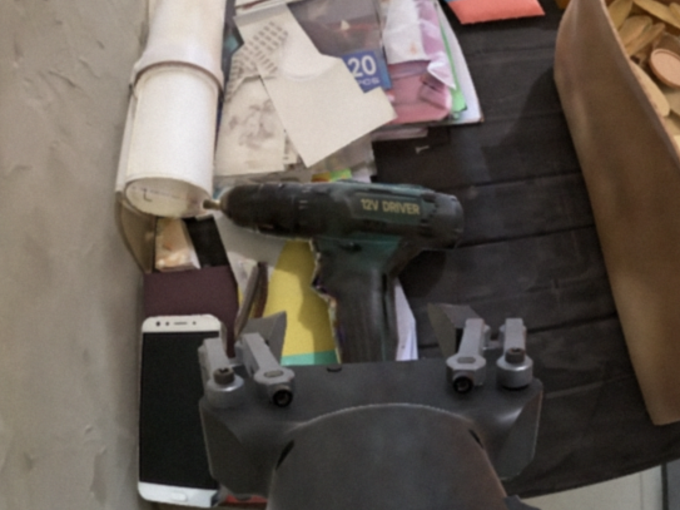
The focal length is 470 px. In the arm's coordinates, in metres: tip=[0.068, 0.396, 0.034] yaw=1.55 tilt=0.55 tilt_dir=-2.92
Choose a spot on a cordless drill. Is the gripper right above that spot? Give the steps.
Cordless drill: pixel (377, 231)
Spot straight below the gripper: (374, 338)
Gap right in the image: about 0.007 m
Gap up in the image: about 0.080 m
Image right, in the arm's axes = (cos(yaw), sin(yaw)) = (cos(1.55), sin(1.55)) = (0.021, 1.000)
Image up, in the arm's axes = (-sin(yaw), cos(yaw)) = (-1.000, 0.021)
Move = gap right * image right + gap up * image up = 0.007 * (0.021, 1.000) + 0.080 * (-1.000, 0.021) = (-0.080, 0.009) m
New position = tip + move = (0.068, 0.396) + (-0.080, 0.009) = (-0.012, 0.405) m
Distance to move = sqrt((-0.080)^2 + 0.009^2) = 0.081 m
Lined up (within 0.02 m)? 0.081 >= 0.02, so no
